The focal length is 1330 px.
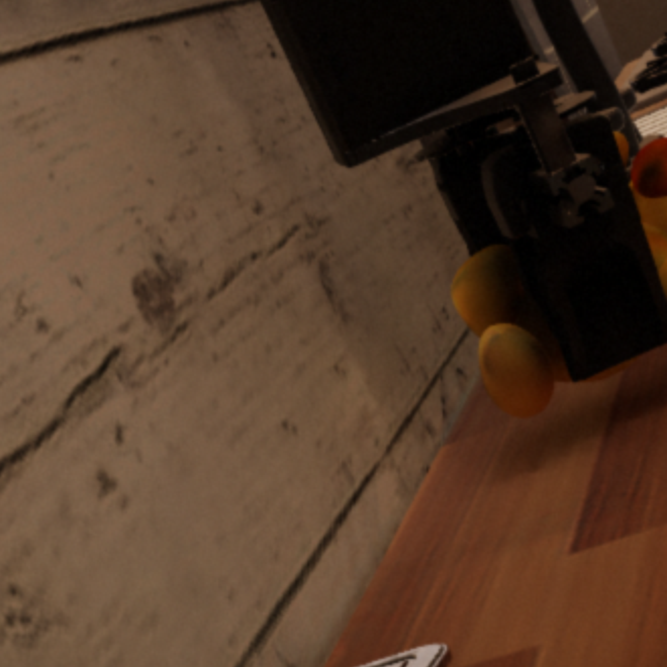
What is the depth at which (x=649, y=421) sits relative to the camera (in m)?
0.28

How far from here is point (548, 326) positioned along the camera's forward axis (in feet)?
0.94

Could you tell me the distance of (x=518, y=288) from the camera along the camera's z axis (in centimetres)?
28.9

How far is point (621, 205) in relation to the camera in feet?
0.87

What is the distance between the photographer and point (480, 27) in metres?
0.28

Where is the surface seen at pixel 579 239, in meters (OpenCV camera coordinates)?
(0.049, -0.019, 0.264)

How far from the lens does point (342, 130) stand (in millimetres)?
276

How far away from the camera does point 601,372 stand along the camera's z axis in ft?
0.94

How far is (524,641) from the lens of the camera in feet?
0.71

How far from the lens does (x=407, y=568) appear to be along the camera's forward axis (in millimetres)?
273
